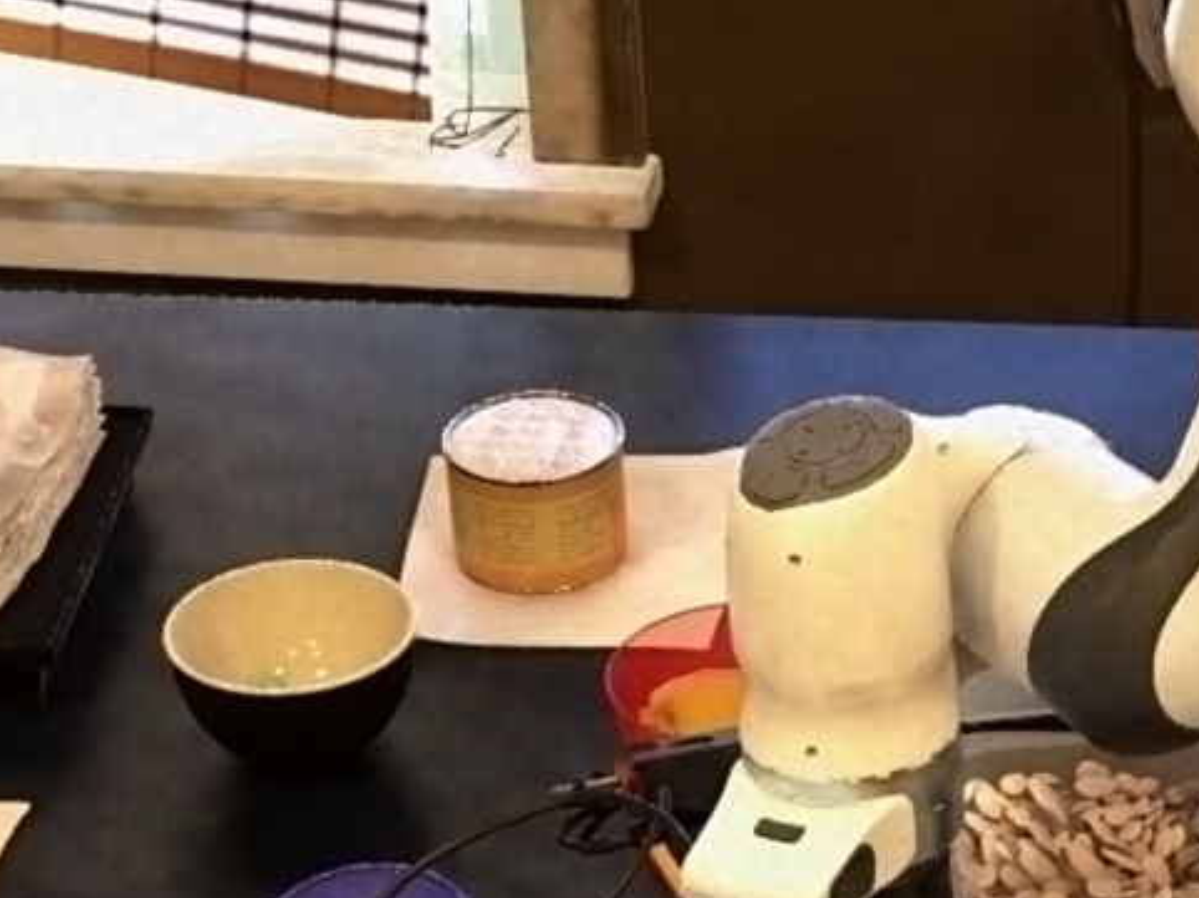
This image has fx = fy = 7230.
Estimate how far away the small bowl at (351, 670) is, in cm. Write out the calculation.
Real size ≈ 10.8 cm
Edges: (171, 669), (412, 669)
Apparent size = 412 - 171 = 241 px
Depth = focal length × real size / apparent size = 7230 × 10.8 / 241 = 324.0 cm
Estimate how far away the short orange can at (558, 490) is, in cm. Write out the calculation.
Real size ≈ 8.3 cm
Edges: (450, 498), (626, 486)
Apparent size = √((626 - 450)² + (498 - 486)²) = 176 px
Depth = focal length × real size / apparent size = 7230 × 8.3 / 176 = 341.0 cm
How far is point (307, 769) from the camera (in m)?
3.270
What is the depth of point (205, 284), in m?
4.357
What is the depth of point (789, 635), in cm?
278.6
